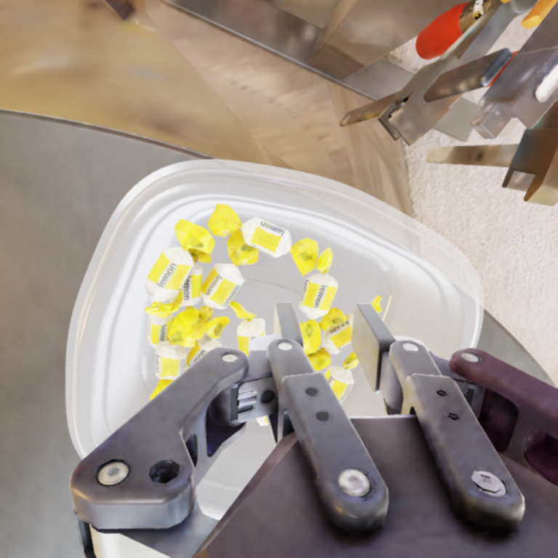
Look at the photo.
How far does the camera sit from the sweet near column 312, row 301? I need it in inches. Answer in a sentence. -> The sweet near column 312, row 301 is at a depth of 8 inches.
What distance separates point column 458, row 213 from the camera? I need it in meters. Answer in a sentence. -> Point column 458, row 213 is at a depth of 0.97 meters.
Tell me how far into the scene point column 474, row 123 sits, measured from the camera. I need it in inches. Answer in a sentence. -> In camera coordinates, point column 474, row 123 has a depth of 7 inches.
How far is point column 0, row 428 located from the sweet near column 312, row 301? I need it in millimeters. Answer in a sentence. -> Going straight from point column 0, row 428 to the sweet near column 312, row 301 covers 209 millimeters.
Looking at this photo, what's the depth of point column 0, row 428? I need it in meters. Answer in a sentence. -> Point column 0, row 428 appears at a camera distance of 0.24 meters.
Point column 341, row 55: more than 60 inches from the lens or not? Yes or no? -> No.
